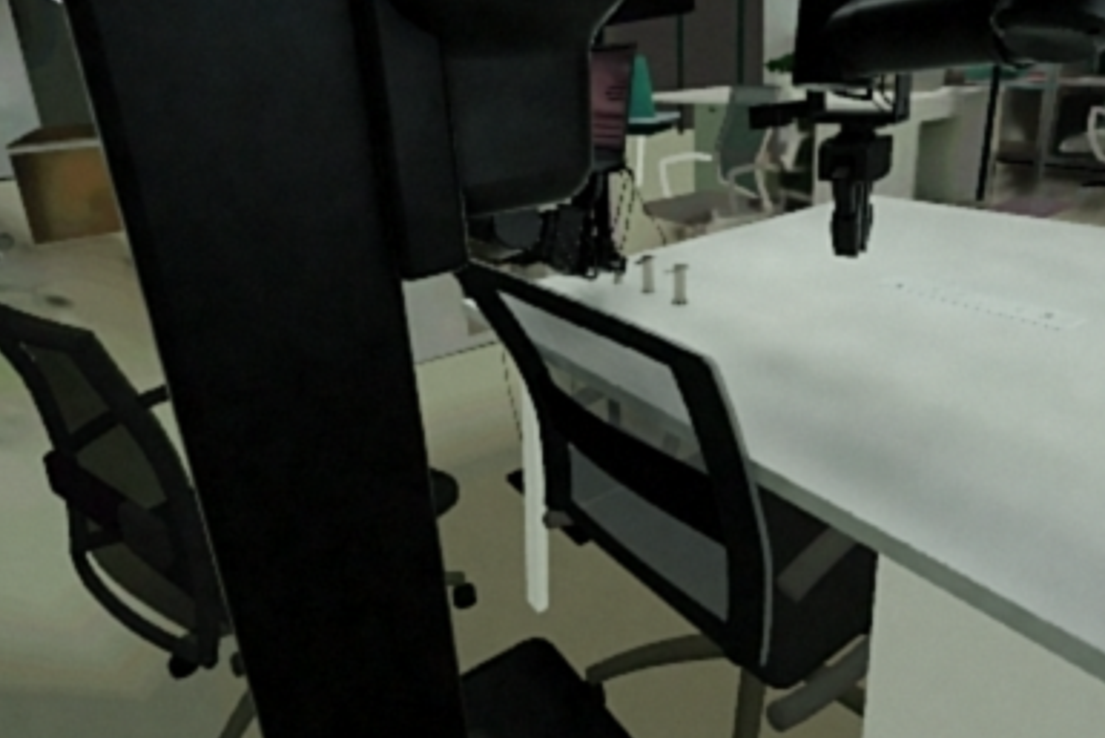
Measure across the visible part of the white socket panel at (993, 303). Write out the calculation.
Physical span ≈ 28.1 cm
Edge pixels: (889, 278), (1075, 324)
Span in pixels = √((1075 - 889)² + (324 - 278)²) = 192 px
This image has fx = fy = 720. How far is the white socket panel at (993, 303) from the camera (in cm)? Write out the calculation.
Depth = focal length · physical span / span in pixels = 720 · 28.1 / 192 = 105.4 cm
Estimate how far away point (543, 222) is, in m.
1.09
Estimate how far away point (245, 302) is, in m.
0.51
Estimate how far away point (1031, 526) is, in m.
0.63
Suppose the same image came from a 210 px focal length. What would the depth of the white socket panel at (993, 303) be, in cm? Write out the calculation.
Depth = focal length · physical span / span in pixels = 210 · 28.1 / 192 = 30.7 cm
